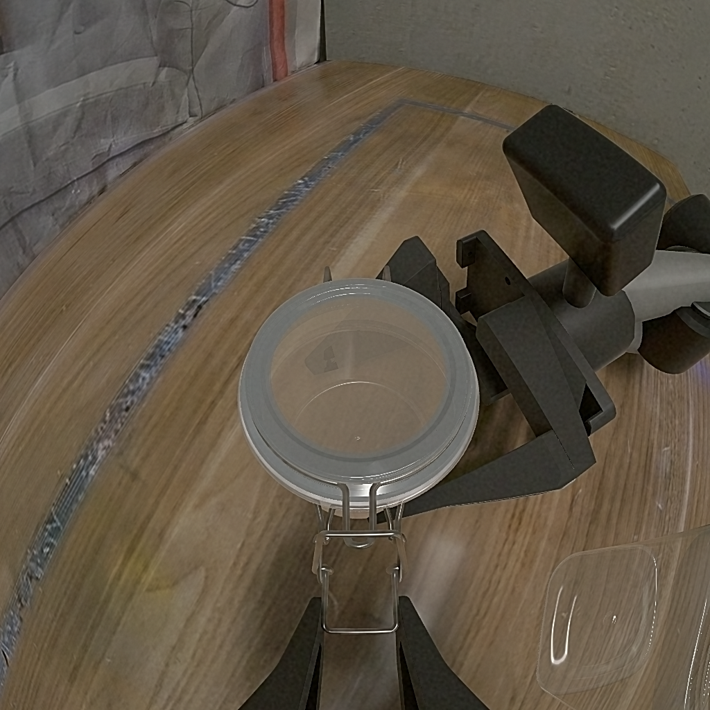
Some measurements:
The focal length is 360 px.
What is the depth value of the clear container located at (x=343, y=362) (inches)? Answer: Estimated at 4.2in.
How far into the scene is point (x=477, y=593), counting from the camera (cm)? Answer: Somewhere near 14.0cm.
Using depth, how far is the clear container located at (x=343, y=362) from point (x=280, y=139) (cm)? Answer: Looks like 36.8cm.
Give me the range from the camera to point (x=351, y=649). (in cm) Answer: Around 12.8cm.
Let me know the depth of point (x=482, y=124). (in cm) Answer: Roughly 38.8cm.
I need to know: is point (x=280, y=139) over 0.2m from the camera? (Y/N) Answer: Y.
